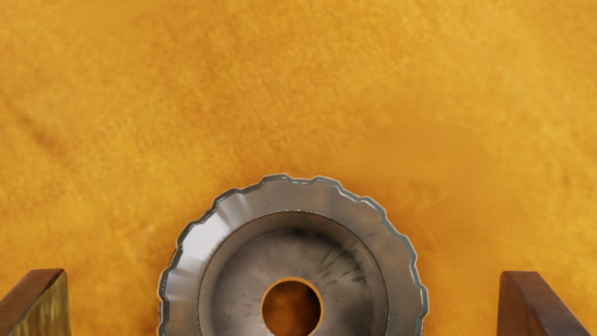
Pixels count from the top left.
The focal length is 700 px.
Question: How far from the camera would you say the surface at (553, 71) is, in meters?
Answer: 0.195 m.

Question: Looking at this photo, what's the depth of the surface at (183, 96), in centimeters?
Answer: 19.1 cm.

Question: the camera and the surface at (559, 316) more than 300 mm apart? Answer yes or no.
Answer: No.

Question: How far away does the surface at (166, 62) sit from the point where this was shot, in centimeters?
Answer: 19.3 cm.

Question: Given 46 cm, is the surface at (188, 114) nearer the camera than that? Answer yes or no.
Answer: Yes.

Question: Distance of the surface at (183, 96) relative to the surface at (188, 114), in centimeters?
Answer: 0.6 cm.

